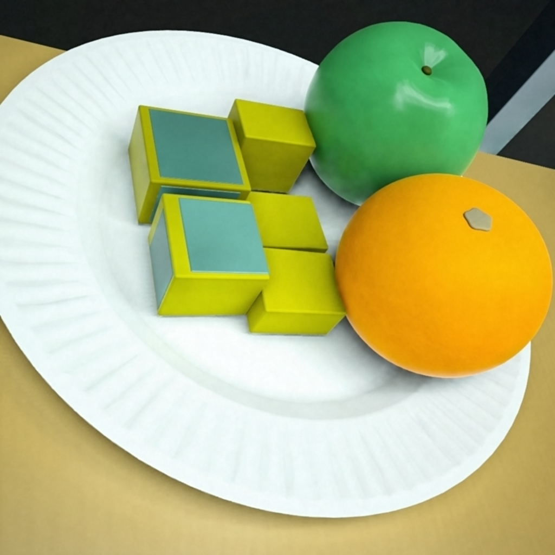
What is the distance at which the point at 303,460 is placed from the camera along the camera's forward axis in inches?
6.41

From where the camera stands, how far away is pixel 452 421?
0.193 m

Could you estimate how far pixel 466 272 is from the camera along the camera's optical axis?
0.168 meters

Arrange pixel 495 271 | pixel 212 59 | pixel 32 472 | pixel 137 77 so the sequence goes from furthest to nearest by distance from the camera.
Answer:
1. pixel 212 59
2. pixel 137 77
3. pixel 495 271
4. pixel 32 472

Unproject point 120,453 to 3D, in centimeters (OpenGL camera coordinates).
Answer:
(-4.6, -5.1, -15.8)

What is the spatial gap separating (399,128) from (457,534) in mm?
145

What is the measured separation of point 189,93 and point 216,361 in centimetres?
13.0

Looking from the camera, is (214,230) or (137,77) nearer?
(214,230)

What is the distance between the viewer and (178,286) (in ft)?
0.561

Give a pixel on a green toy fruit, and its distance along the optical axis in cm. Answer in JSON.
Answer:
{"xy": [426, 99], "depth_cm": 20.0}

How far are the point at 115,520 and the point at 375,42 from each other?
0.610 ft

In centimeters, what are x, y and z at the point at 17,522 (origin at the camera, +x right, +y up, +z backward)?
(-6.7, -6.3, -13.9)

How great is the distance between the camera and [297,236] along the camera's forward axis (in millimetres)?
215

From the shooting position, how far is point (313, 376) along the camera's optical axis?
197 millimetres

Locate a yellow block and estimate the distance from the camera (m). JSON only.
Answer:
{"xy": [292, 304], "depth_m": 0.188}

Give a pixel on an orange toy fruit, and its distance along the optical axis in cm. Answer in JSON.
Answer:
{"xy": [425, 279], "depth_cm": 16.9}

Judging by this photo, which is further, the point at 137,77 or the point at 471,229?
the point at 137,77

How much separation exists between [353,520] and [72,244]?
5.03 inches

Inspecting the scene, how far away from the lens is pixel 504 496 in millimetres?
203

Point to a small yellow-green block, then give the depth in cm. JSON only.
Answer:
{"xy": [272, 164], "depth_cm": 22.5}

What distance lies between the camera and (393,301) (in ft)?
0.571
